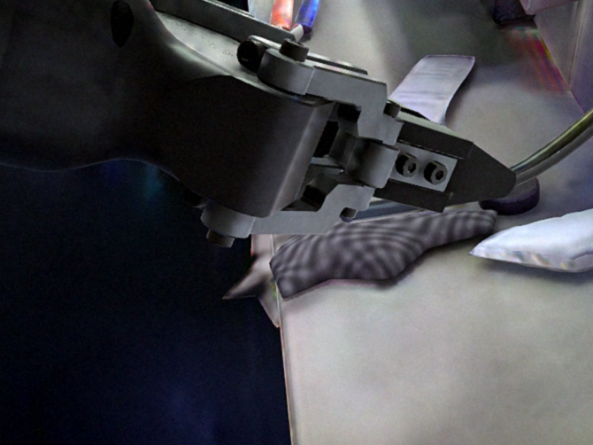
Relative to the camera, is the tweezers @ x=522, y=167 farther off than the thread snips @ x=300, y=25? no
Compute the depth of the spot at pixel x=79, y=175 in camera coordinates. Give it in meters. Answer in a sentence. The z-distance from the camera to the spot at pixel x=79, y=175 is 1.098m.
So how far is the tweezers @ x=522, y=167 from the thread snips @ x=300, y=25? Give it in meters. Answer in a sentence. Going straight from the tweezers @ x=522, y=167 to the thread snips @ x=300, y=25 covers 0.279m.
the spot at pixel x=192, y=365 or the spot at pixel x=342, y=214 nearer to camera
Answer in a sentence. In the depth comparison of the spot at pixel x=192, y=365 and the spot at pixel x=342, y=214, the closer one is the spot at pixel x=342, y=214.
